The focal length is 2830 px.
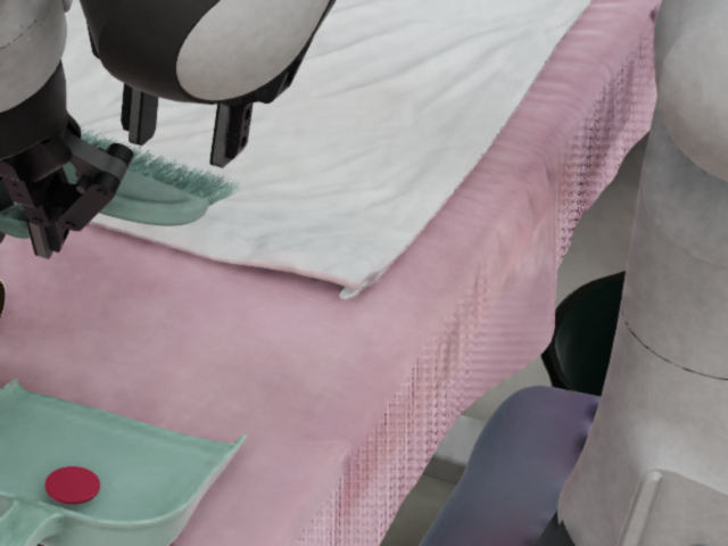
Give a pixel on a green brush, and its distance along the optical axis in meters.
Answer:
[189, 200], 1.485 meters

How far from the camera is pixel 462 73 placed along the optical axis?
6.157 feet

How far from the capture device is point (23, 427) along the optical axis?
5.075 feet

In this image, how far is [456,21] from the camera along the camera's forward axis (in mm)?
1933

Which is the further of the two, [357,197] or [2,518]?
[357,197]

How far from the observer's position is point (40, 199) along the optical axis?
135.0 cm

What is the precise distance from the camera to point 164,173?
1.540m

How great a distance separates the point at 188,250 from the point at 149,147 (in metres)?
0.113

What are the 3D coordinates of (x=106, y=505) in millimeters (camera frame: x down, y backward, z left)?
(123, -1499, 137)

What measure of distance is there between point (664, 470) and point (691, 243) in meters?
0.126

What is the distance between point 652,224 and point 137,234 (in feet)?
1.404

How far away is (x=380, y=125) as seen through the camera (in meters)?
1.820

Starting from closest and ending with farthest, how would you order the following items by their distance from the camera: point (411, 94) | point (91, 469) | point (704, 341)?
point (704, 341)
point (91, 469)
point (411, 94)

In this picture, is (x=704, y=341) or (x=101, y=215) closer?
(x=704, y=341)

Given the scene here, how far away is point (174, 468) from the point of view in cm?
152.8

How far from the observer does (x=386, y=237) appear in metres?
1.711

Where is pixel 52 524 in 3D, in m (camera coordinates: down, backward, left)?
(0.129, -1.442, 0.159)

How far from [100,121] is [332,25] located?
0.204m
